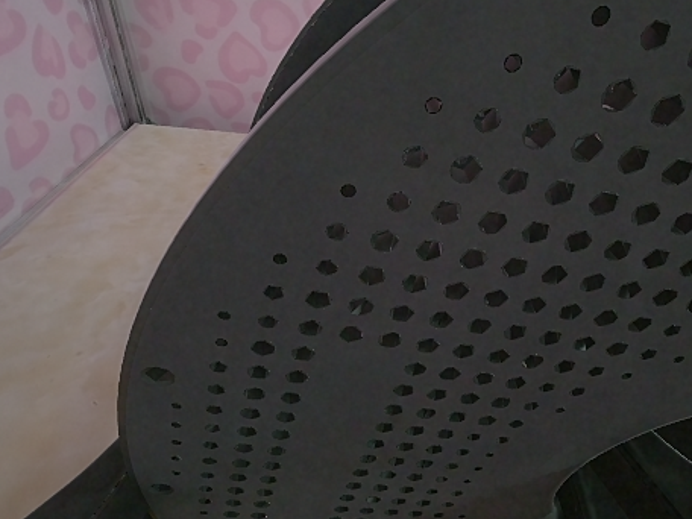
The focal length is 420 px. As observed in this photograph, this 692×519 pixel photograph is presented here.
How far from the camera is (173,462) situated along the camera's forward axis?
0.225 ft

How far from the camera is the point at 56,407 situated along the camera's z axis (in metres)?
0.343

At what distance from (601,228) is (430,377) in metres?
0.027

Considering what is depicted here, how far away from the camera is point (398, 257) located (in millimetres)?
41

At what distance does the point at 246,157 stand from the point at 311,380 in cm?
3.1

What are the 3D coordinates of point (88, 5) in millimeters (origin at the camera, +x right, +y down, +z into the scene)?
(-337, -346, 572)

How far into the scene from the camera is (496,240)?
0.039 metres

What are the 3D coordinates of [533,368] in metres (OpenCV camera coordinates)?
(0.024, 0.013, 0.052)

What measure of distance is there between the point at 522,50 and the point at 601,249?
0.88 inches

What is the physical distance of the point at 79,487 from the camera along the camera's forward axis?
0.072m

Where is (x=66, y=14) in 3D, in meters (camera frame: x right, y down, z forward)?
(-0.347, -0.316, 0.546)

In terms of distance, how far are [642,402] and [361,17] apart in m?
0.084

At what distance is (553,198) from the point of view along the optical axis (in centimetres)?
3.7

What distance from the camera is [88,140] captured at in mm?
622

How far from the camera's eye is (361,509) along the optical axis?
8.0cm

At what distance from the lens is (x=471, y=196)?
3.6 centimetres
